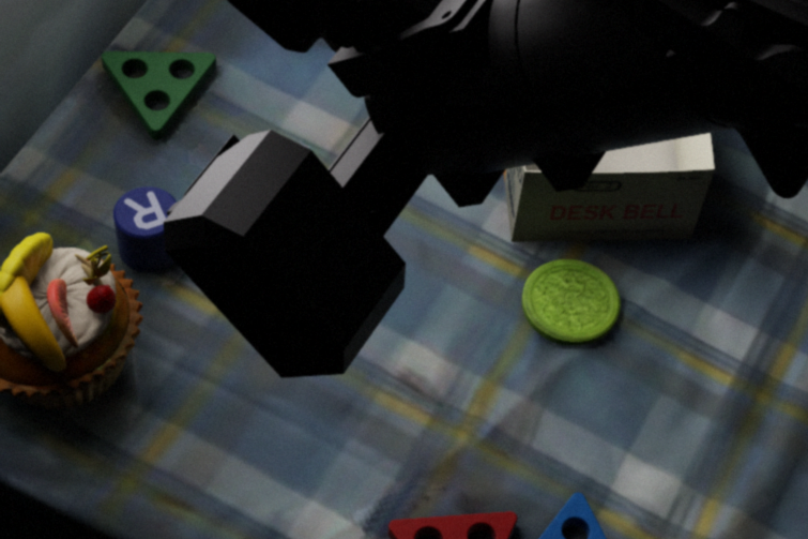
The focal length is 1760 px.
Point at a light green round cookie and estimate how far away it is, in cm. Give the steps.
Pixel: (552, 300)
Edges: (522, 302), (620, 302)
Size in the image = 620 − 522 = 98 px
Actual size ≈ 4.5 cm
Depth = focal length × actual size ÷ size in the image = 1760 × 4.5 ÷ 98 = 80.8 cm
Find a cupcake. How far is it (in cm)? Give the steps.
Pixel: (92, 318)
Edges: (71, 247), (71, 408)
Size in the image = 408 − 247 = 161 px
Actual size ≈ 6.9 cm
Depth = focal length × actual size ÷ size in the image = 1760 × 6.9 ÷ 161 = 75.4 cm
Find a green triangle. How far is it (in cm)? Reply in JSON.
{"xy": [158, 71], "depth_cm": 84.3}
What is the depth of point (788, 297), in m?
0.83
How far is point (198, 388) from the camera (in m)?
0.76
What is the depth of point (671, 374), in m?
0.80
